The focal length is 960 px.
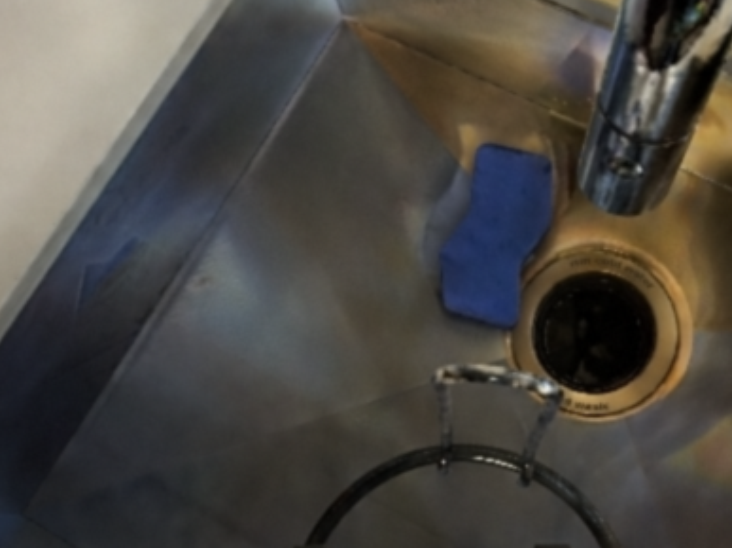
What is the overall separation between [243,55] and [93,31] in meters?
0.102

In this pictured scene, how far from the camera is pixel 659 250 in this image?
2.171 ft

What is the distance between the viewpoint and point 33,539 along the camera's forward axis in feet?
2.056

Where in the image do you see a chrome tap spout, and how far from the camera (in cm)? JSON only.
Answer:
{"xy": [664, 85], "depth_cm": 21.7}

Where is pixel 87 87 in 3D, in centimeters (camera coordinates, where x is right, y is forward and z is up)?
(-16.0, 57.1, 10.8)

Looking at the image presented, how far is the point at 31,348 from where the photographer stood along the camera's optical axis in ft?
1.940

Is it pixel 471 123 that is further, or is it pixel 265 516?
pixel 471 123

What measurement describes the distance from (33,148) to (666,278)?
41.6 centimetres

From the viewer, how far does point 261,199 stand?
0.715 meters

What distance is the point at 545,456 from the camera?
0.633 m

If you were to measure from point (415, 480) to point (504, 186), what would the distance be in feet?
0.696

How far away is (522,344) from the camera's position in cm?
66.2

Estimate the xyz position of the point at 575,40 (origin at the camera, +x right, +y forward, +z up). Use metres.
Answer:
(0.132, 0.587, 0.147)

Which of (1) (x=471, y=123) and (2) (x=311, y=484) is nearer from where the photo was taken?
(2) (x=311, y=484)

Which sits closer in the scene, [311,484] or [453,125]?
[311,484]

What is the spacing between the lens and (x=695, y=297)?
648 mm

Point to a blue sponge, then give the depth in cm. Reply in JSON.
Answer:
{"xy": [522, 186], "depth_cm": 66.8}

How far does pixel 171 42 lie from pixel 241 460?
0.912 feet

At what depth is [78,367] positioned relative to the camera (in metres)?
0.648
